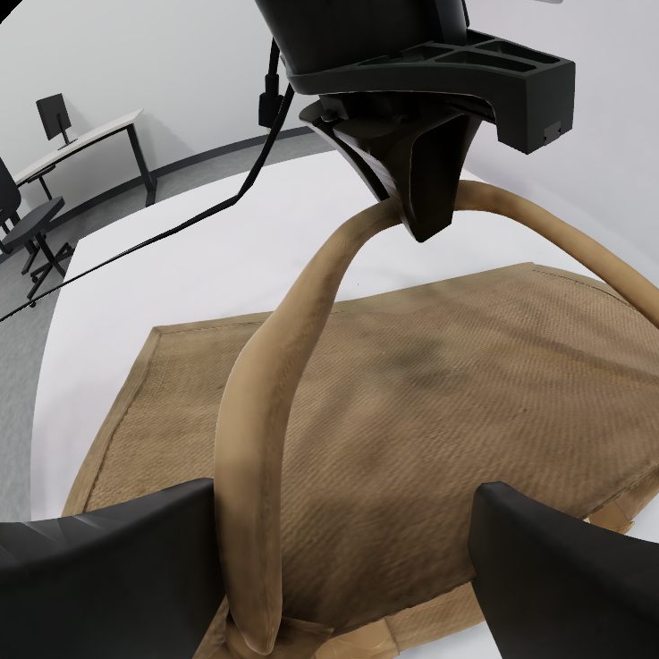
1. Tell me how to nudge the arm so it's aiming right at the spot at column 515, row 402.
The move is 6.8 cm to the right and 1.1 cm up.
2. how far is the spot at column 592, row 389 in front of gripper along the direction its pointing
6.7 cm or so.
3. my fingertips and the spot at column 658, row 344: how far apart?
approx 21.4 cm
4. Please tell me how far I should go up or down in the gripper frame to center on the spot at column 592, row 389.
You need 1.6 cm up.
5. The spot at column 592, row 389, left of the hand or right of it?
Confirmed: right.
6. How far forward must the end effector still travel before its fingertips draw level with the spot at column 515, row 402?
Around 7.0 cm forward.
